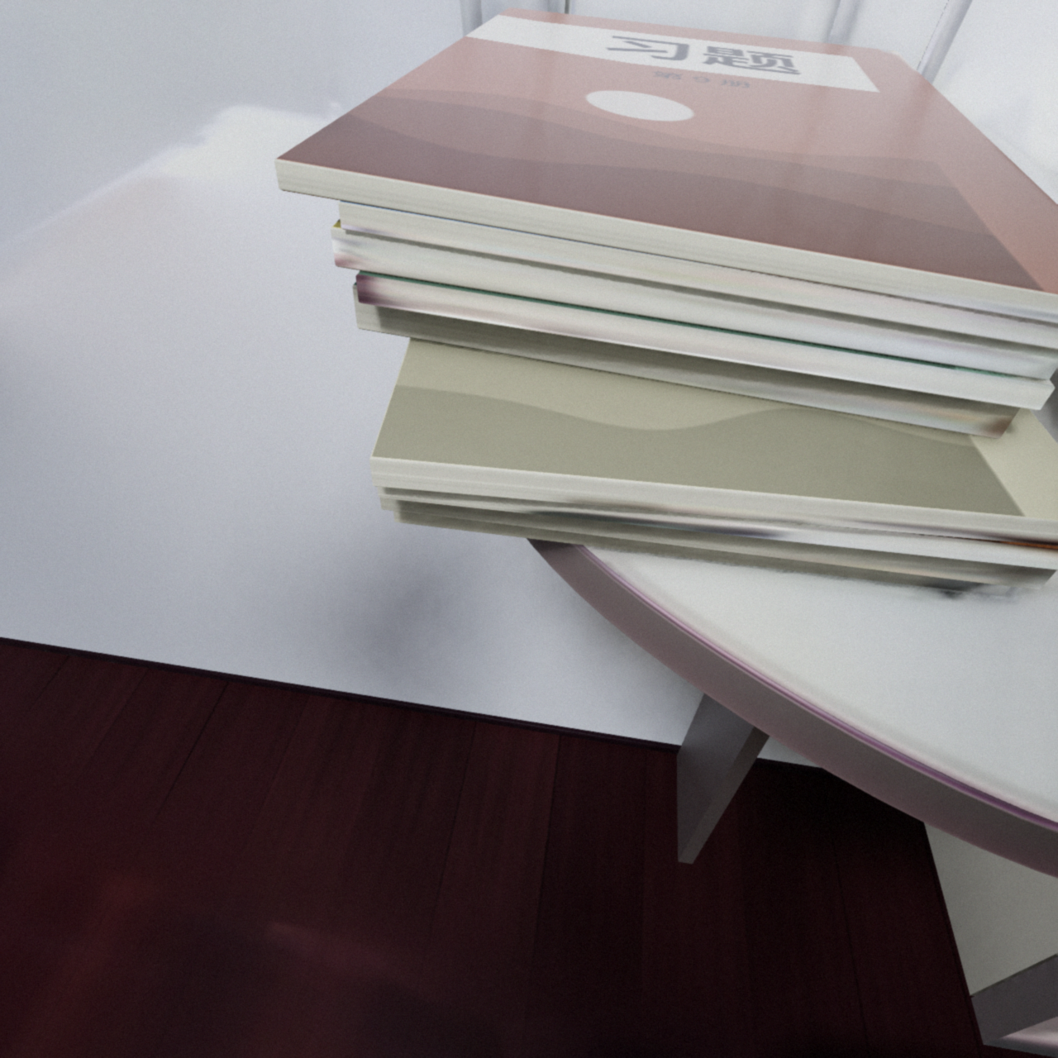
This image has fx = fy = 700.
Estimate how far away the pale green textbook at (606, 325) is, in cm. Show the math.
Real span ~ 18.2 cm
Opposite edges: (357, 286), (1049, 396)
Apparent span = sqrt((1049 - 357)**2 + (396 - 286)**2) = 701 px
Distance = focal length * real span / apparent span = 700 * 18.2 / 701 = 18.2 cm
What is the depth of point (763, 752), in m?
0.955
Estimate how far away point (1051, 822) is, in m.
0.160
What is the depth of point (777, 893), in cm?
85.4
